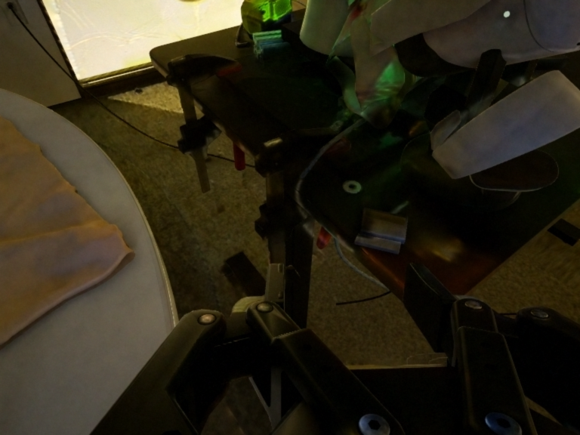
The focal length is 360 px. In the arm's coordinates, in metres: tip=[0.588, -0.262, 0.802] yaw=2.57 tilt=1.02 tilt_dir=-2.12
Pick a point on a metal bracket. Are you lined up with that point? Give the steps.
Metal bracket: pixel (373, 226)
Going straight down, the gripper lands: below the picture
Gap right in the picture ≈ 0.054 m
Gap up in the picture ≈ 0.120 m
Picture right, in the arm's axes = (cos(yaw), sin(yaw)) = (cos(2.57), sin(2.57)) = (-0.841, 0.541)
Picture up, in the arm's axes = (-sin(yaw), cos(yaw)) = (-0.541, -0.841)
Move = gap right × picture right + gap up × picture up = 0.054 × (-0.841, 0.541) + 0.120 × (-0.541, -0.841) = (-0.110, -0.072) m
Goal = tip + move = (0.588, -0.262) + (-0.110, -0.072) = (0.478, -0.334) m
Length of the move = √((-0.110)² + (-0.072)²) = 0.131 m
Lined up (within 0.02 m)? 0.131 ≥ 0.02, so no
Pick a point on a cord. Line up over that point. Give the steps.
Cord: pixel (313, 163)
Going straight down, the gripper lands: below the picture
Gap right in the picture ≈ 0.003 m
Gap up in the picture ≈ 0.202 m
Picture right, in the arm's axes = (cos(yaw), sin(yaw)) = (cos(2.57), sin(2.57)) = (-0.841, 0.541)
Picture up, in the arm's axes = (-sin(yaw), cos(yaw)) = (-0.541, -0.841)
Move = gap right × picture right + gap up × picture up = 0.003 × (-0.841, 0.541) + 0.202 × (-0.541, -0.841) = (-0.112, -0.168) m
Goal = tip + move = (0.588, -0.262) + (-0.112, -0.168) = (0.476, -0.430) m
Length of the move = √((-0.112)² + (-0.168)²) = 0.202 m
Lined up before the move (within 0.02 m)? 0.202 ≥ 0.02, so no
